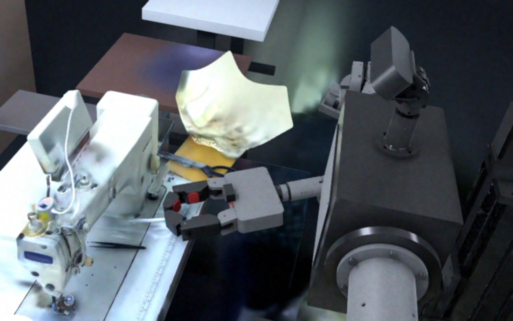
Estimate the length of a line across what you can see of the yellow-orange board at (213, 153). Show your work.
True size: about 17.3 cm
Edge pixels: (180, 145), (237, 160)
Apparent size = sqrt((237 - 180)^2 + (160 - 145)^2) = 59 px
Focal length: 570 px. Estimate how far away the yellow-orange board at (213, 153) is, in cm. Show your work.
Distance = focal length * true size / apparent size = 570 * 17.3 / 59 = 167.1 cm
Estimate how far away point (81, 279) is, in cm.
125.5
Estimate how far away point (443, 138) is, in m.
0.969
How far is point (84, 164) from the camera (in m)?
1.208
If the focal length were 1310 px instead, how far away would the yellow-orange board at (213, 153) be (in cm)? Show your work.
Distance = focal length * true size / apparent size = 1310 * 17.3 / 59 = 384.1 cm
